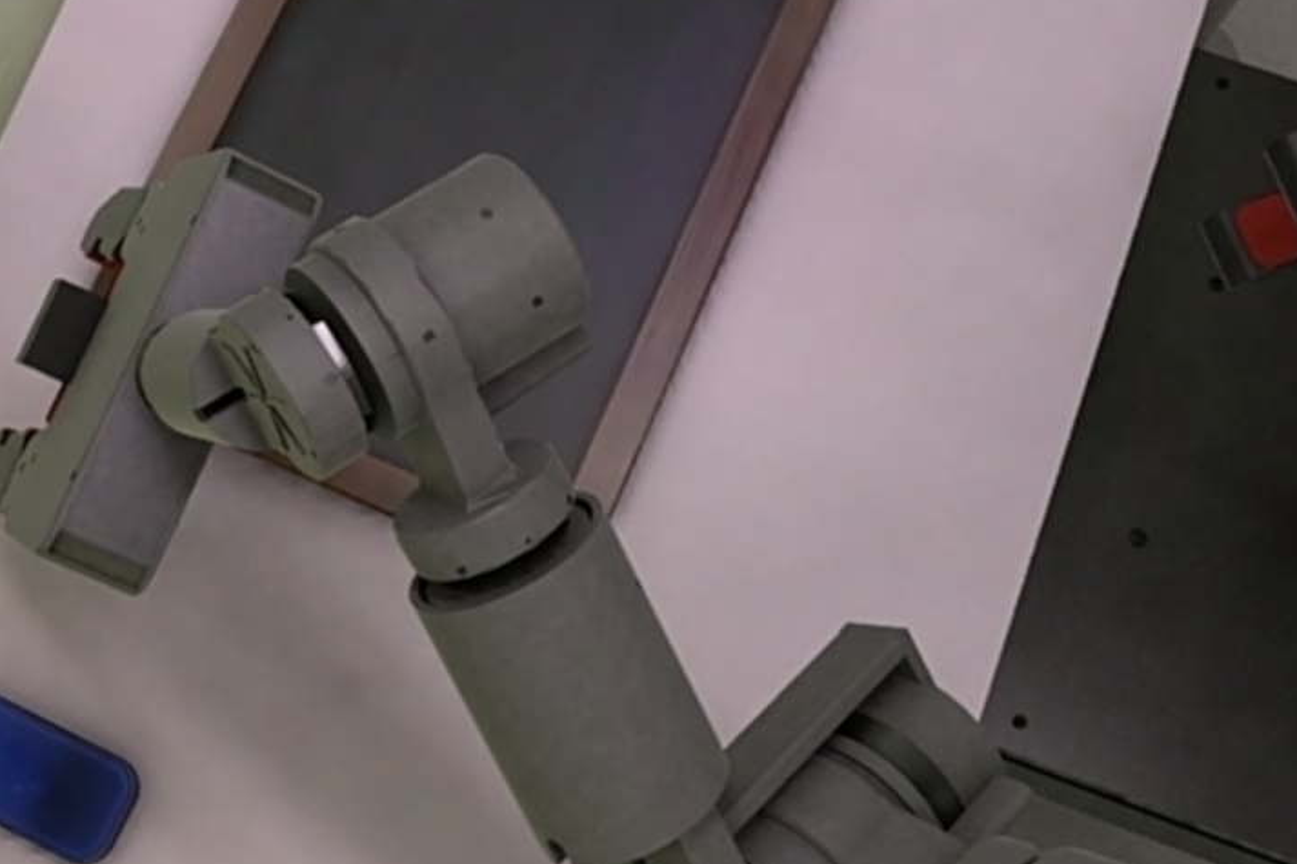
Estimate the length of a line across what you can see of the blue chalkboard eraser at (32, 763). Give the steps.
True span ≈ 5.7 cm
Opposite edges: (0, 827), (54, 722)
Apparent span = sqrt((54 - 0)^2 + (827 - 722)^2) = 118 px
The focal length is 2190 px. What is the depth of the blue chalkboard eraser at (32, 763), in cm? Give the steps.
Distance from the camera = focal length * true span / apparent span = 2190 * 5.7 / 118 = 105.8 cm
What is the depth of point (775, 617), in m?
1.123
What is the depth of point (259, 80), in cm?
120.7
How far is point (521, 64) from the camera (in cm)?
120.4
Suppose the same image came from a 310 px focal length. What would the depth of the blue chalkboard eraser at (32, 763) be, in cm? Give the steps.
Distance from the camera = focal length * true span / apparent span = 310 * 5.7 / 118 = 15.0 cm
